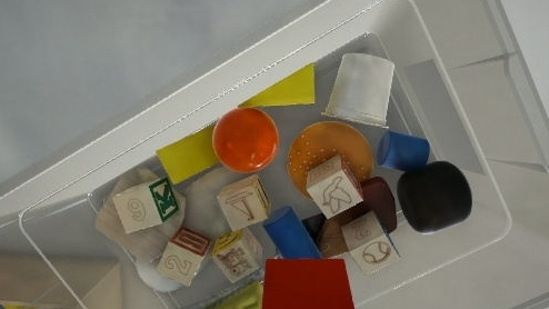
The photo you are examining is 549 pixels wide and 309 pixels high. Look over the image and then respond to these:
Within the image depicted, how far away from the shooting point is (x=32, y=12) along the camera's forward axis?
26.4cm

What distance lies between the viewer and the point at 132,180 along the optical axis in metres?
0.268

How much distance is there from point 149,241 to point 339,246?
16.2 centimetres

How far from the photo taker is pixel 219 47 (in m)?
0.259

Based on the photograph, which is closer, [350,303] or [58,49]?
[350,303]

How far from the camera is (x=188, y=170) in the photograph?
251mm

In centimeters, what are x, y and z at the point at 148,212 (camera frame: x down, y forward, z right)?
(4.3, 23.8, -9.2)

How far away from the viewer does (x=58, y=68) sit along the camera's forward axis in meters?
0.271

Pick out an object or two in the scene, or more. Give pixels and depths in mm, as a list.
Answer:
- round red-orange toy (256, 141): 218 mm
- toy burger bun (311, 147): 250 mm
- white container (350, 102): 214 mm
- black toy (436, 190): 217 mm
- yellow block (192, 159): 252 mm
- letter block (148, 205): 237 mm

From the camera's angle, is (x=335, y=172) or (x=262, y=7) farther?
(x=262, y=7)

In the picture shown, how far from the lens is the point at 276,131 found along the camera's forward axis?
23.3 centimetres

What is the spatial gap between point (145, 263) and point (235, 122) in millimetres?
167

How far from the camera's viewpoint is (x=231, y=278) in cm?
25.8

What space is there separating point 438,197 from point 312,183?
0.088 meters

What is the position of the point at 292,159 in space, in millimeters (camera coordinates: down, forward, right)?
(4, 258, 15)

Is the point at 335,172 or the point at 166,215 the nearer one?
the point at 335,172

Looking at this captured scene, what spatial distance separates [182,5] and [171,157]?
0.119m

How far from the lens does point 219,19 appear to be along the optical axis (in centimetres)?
25.5
